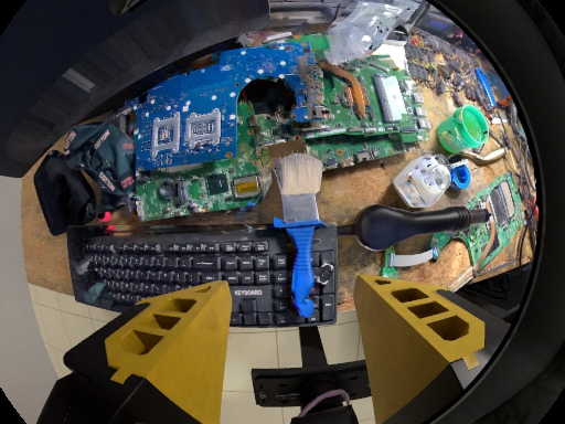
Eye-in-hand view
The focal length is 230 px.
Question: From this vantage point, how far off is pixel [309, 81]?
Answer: Looks like 0.249 m.

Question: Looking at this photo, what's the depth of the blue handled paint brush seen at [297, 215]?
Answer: Depth: 0.265 m.

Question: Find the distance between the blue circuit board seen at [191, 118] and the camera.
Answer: I'd say 0.261 m.

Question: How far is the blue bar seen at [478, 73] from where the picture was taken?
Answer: 0.286 m or so.

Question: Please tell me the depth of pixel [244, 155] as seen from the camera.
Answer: Looks like 0.287 m.

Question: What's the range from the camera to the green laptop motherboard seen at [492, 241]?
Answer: Around 0.282 m.

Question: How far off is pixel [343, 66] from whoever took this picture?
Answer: Around 0.264 m.

